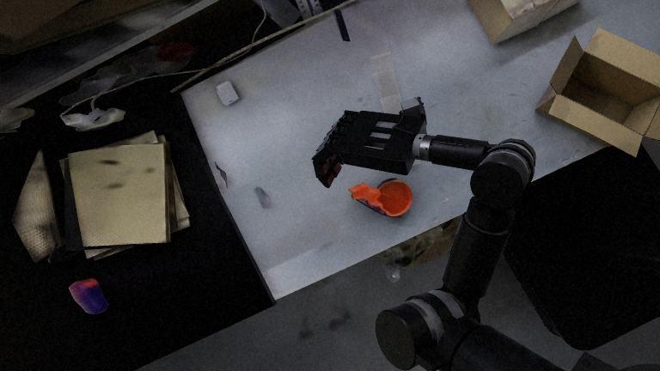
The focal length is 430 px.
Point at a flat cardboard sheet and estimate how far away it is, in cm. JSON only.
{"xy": [100, 182], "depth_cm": 105.8}
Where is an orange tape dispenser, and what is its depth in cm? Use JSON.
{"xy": [394, 202], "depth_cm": 105.3}
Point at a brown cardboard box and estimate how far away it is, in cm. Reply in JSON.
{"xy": [588, 103], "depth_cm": 101.9}
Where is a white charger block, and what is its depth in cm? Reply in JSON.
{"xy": [226, 87], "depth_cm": 111.3}
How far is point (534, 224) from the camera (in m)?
1.40
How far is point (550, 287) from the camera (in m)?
1.39
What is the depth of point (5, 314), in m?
1.14
